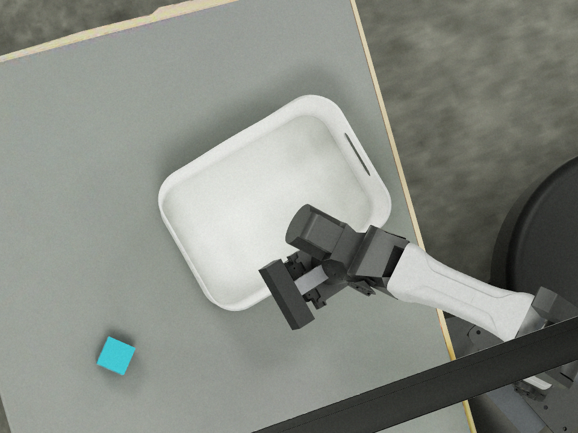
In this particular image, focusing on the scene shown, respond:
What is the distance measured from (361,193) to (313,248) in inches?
11.81

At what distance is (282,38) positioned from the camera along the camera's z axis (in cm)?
323.3

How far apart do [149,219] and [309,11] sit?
1.201ft

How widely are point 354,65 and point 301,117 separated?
0.11 metres

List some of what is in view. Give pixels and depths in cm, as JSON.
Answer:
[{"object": "blue cube", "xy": [111, 353], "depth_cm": 312.9}]

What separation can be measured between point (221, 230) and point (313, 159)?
0.16m

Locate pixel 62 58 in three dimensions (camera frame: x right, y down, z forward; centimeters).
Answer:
(-30.9, -21.6, 319.6)

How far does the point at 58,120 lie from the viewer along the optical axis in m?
3.19

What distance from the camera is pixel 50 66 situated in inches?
125.71

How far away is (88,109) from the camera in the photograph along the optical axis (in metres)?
3.19

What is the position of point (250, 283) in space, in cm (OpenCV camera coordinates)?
(-5.2, 9.2, 319.1)

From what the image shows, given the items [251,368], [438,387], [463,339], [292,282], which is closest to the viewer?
[438,387]

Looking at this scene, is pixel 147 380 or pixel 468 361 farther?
pixel 147 380

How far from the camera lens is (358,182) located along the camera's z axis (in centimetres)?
322.3

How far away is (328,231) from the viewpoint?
9.590 feet

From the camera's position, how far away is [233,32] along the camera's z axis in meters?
3.23

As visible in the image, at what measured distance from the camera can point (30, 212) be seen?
3.17 m
